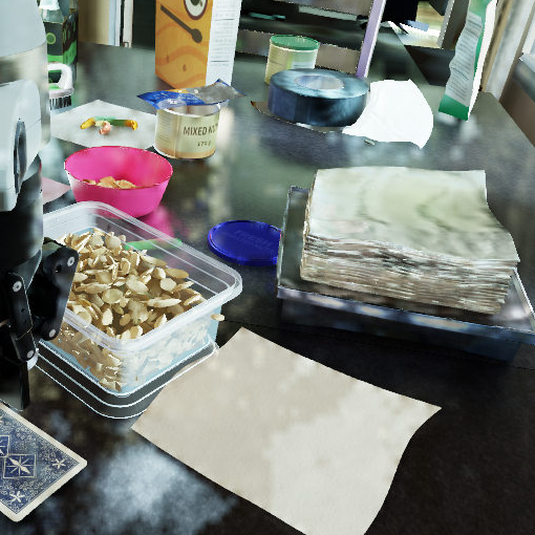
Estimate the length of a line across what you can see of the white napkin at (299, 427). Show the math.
Physical span ≈ 16.1 cm
Opposite edges: (201, 369), (391, 482)
Span in pixels = √((391 − 201)² + (482 − 369)²) = 221 px
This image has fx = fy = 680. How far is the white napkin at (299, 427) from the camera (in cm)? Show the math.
Depth = focal length × physical span ÷ span in pixels = 680 × 16.1 ÷ 221 = 49.5 cm
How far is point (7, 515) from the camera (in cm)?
40.8
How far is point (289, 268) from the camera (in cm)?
61.0
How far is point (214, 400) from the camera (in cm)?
50.7
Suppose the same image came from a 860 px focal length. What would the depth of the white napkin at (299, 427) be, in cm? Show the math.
Depth = focal length × physical span ÷ span in pixels = 860 × 16.1 ÷ 221 = 62.7 cm
